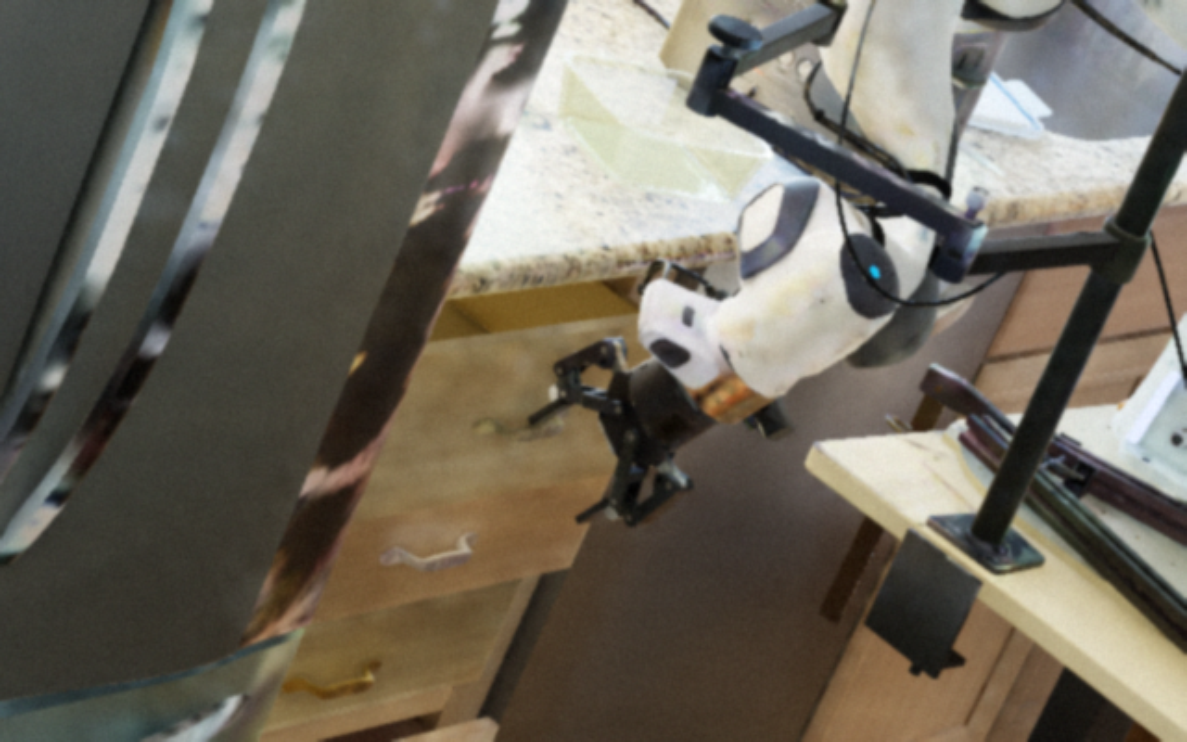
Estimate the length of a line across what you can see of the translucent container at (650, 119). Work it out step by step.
Actual span ~ 19.3 cm
Edge pixels: (558, 112), (773, 151)
Span in the image = sqrt((773 - 558)**2 + (151 - 112)**2) = 219 px
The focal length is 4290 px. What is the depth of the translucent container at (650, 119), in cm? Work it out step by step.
Distance = focal length * actual span / span in the image = 4290 * 19.3 / 219 = 378.1 cm
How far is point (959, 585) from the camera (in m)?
3.420
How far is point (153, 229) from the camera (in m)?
2.852
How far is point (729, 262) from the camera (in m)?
3.764
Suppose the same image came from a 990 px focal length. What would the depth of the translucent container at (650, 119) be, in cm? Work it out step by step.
Distance = focal length * actual span / span in the image = 990 * 19.3 / 219 = 87.2 cm
